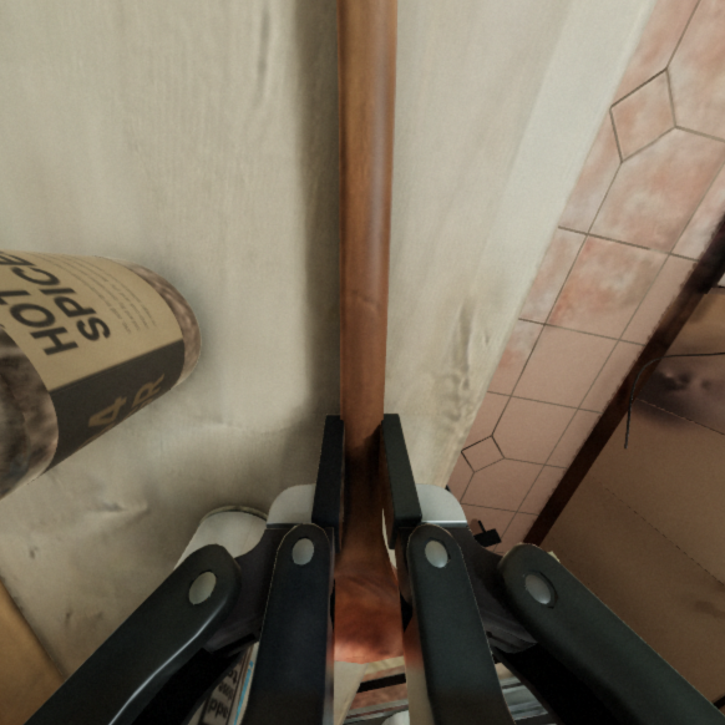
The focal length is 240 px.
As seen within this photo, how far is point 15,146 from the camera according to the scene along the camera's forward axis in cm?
7.3

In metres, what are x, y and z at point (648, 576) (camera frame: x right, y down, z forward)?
(1.102, 0.819, 0.999)

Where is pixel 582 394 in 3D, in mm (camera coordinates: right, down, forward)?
(1073, 144, 1217)

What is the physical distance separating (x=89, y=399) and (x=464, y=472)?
157.1 centimetres

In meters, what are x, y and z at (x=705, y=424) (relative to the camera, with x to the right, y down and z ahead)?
(1.223, 0.211, 0.913)

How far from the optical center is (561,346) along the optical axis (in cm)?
111.9

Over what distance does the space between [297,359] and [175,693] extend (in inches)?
3.60

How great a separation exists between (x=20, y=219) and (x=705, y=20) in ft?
5.555

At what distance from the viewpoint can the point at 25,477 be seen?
0.156 ft

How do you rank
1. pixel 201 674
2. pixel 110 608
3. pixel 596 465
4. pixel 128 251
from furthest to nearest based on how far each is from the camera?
pixel 596 465
pixel 110 608
pixel 128 251
pixel 201 674

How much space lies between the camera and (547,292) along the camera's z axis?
3.357ft

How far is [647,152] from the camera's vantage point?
0.861 metres

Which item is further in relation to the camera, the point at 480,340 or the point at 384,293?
the point at 480,340

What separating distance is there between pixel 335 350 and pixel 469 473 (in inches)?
60.28

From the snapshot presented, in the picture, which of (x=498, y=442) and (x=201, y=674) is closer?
(x=201, y=674)

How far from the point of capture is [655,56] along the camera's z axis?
0.766m

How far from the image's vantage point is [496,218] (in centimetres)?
9.1

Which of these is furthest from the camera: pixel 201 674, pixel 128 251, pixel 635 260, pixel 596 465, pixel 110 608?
pixel 596 465

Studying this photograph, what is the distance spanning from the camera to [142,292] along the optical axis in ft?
0.238

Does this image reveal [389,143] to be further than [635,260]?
No

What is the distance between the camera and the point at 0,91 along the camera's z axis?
68 mm

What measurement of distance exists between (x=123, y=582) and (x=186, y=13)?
0.293 metres

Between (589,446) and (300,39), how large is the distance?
179.7 centimetres
